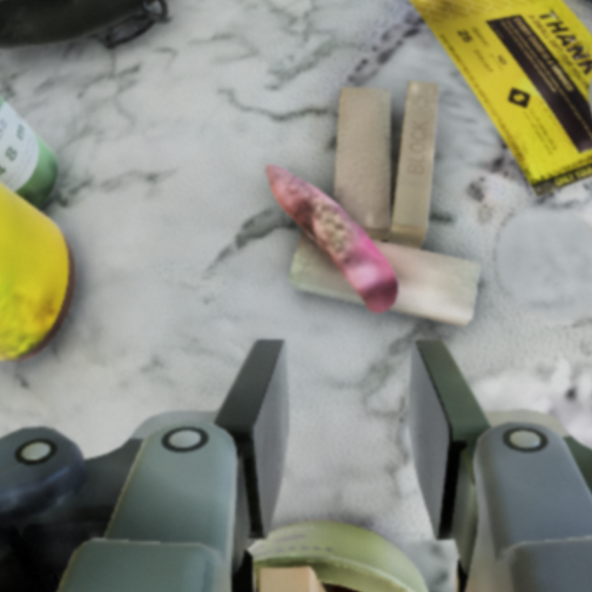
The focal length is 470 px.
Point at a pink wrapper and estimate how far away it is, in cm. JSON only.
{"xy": [366, 267], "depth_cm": 18.8}
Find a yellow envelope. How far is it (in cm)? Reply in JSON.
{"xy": [551, 65], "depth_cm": 24.0}
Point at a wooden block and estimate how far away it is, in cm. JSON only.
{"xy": [406, 232], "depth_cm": 19.2}
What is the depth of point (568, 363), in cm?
18.7
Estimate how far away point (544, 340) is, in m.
0.191
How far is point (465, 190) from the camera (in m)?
0.217
